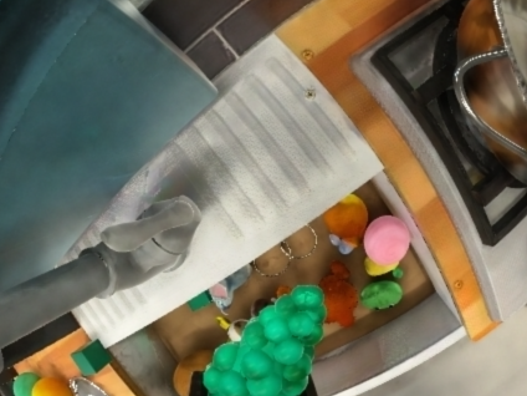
Compute the x-y correction (end-effector frame, no approach) needed to point the gripper at the grey faucet spout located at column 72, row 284. Measure in meters.
Answer: 0.083 left / 0.038 up
Does the TCP fall short of the orange brown plush toy located at column 342, row 314 after 0.04 m along its heading?
Answer: yep
Q: fingertip offset to the grey faucet lever in gripper frame, in meters?
Answer: 0.045 left / 0.047 up / 0.050 forward
To point the jaws dead-on at the pink round toy located at column 392, row 237, how much should they move horizontally and vertically in the gripper's frame, in meters?
Answer: 0.120 right / 0.035 up
distance from fingertips to the green cube located at column 88, row 358, in meters? Leave out the unit.
Answer: 0.216
How far forward, along the gripper's axis, is the grey faucet spout from the tips of the jaws, in meters? Leave out the unit.
Answer: 0.020
Side offset from my fingertips to the orange brown plush toy located at column 342, row 314, in meters?
Answer: 0.086 right
